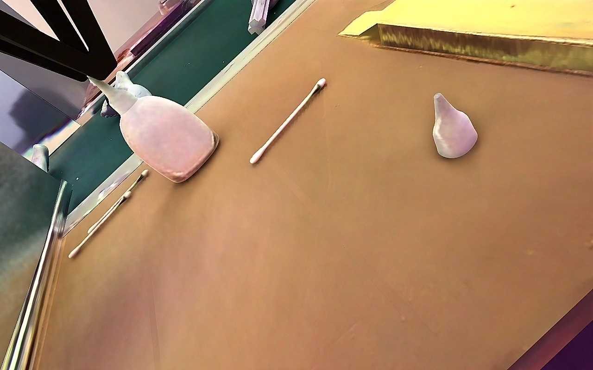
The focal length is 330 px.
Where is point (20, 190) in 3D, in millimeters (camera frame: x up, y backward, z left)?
(-6, -321, 266)

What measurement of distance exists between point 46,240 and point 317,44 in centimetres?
29.4

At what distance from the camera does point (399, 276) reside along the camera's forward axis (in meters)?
0.113

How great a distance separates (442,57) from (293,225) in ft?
0.366

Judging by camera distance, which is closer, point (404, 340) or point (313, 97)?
point (404, 340)

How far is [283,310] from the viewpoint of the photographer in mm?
131

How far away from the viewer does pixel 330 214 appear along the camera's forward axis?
5.79 inches

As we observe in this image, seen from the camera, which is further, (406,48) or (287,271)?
(406,48)

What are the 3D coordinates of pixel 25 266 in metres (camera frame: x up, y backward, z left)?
(-0.065, -0.264, 0.214)

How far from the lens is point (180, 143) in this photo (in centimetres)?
22.9

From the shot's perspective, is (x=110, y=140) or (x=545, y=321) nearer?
(x=545, y=321)

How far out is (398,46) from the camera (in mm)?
193

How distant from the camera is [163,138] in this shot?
0.223m

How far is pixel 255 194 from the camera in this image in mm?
187

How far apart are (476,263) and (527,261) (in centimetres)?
1.3

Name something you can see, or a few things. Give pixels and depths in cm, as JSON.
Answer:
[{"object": "white plastic bottle", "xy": [148, 123], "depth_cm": 21.7}, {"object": "cotton swab", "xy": [75, 251], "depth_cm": 27.7}]

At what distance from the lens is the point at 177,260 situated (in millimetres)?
192

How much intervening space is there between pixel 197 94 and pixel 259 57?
0.272 ft
